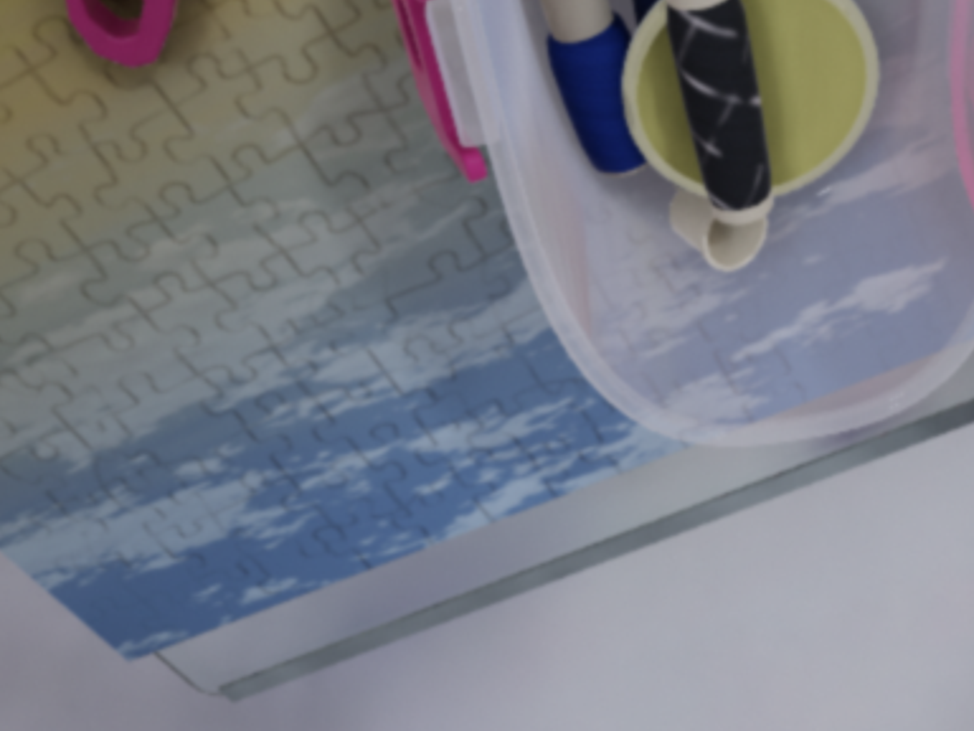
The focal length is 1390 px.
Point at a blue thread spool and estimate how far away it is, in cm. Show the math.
Position in the image: (599, 112)
Edges: (556, 83), (623, 71)
Apparent span = √((623 − 556)² + (83 − 71)²) = 68 px
Physical span ≈ 1.3 cm
Depth = focal length × physical span / apparent span = 1390 × 1.3 / 68 = 26.6 cm
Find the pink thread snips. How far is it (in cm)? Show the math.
Position in the image: (143, 41)
Edges: (73, 25), (172, 25)
Apparent span = 172 − 73 = 99 px
Physical span ≈ 1.7 cm
Depth = focal length × physical span / apparent span = 1390 × 1.7 / 99 = 23.9 cm
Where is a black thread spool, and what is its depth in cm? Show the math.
Position in the image: (714, 112)
Edges: (685, 106), (758, 93)
Apparent span = √((758 − 685)² + (106 − 93)²) = 74 px
Physical span ≈ 1.3 cm
Depth = focal length × physical span / apparent span = 1390 × 1.3 / 74 = 24.4 cm
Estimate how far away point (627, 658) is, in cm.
34.0
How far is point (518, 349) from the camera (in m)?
0.31
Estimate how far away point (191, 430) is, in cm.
32.1
